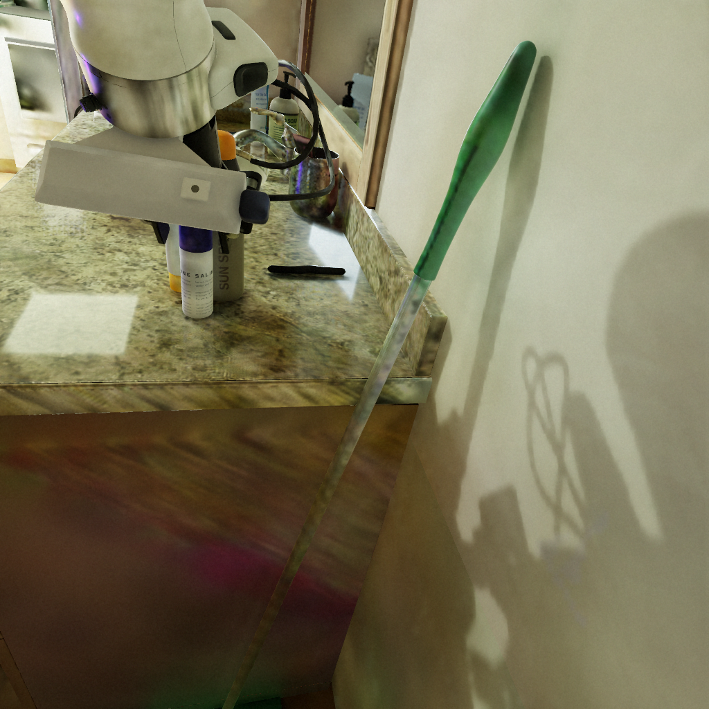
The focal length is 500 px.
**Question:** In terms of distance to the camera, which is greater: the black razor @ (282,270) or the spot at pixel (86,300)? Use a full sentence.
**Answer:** Of the black razor @ (282,270) and the spot at pixel (86,300), the camera is farther from the black razor @ (282,270).

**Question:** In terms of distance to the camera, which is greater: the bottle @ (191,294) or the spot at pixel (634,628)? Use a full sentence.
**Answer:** Of the bottle @ (191,294) and the spot at pixel (634,628), the camera is farther from the bottle @ (191,294).

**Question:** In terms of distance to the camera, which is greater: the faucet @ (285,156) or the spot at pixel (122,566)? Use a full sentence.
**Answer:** Of the faucet @ (285,156) and the spot at pixel (122,566), the camera is farther from the faucet @ (285,156).

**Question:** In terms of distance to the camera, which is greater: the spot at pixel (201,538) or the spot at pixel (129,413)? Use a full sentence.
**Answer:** Of the spot at pixel (201,538) and the spot at pixel (129,413), the camera is farther from the spot at pixel (201,538).

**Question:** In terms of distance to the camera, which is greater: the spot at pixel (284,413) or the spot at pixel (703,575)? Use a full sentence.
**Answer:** Of the spot at pixel (284,413) and the spot at pixel (703,575), the camera is farther from the spot at pixel (284,413).

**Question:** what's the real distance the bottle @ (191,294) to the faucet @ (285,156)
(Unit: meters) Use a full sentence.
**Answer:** In the real scene, the bottle @ (191,294) and the faucet @ (285,156) are separated by 0.621 m, point to point.

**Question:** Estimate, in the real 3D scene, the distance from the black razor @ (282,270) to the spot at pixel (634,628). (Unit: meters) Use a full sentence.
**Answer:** Taking depth into account, the black razor @ (282,270) and the spot at pixel (634,628) are 0.561 m apart.

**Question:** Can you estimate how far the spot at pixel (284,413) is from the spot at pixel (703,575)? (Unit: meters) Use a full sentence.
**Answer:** The actual distance between the spot at pixel (703,575) and the spot at pixel (284,413) is close to 0.400 m.

